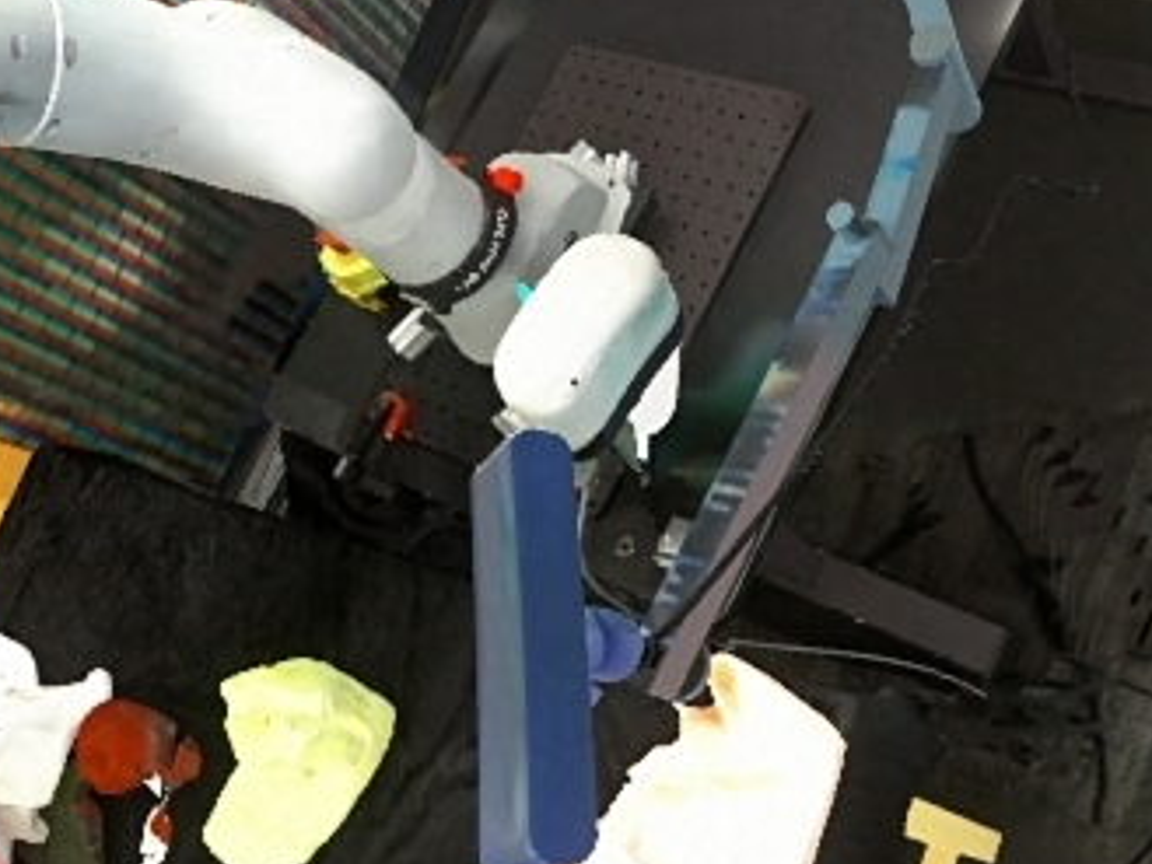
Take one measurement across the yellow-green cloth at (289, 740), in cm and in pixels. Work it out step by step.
Real span ≈ 18.0 cm
Edge pixels: (215, 852), (336, 671)
Span in the image = √((336 - 215)² + (852 - 671)²) = 218 px
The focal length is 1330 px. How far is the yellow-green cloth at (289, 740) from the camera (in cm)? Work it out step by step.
Depth = focal length × real span / span in the image = 1330 × 18.0 / 218 = 109.8 cm
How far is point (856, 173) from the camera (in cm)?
124.5
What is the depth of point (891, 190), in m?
0.685
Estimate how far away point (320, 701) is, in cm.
104.7
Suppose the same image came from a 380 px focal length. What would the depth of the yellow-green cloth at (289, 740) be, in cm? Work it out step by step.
Depth = focal length × real span / span in the image = 380 × 18.0 / 218 = 31.4 cm
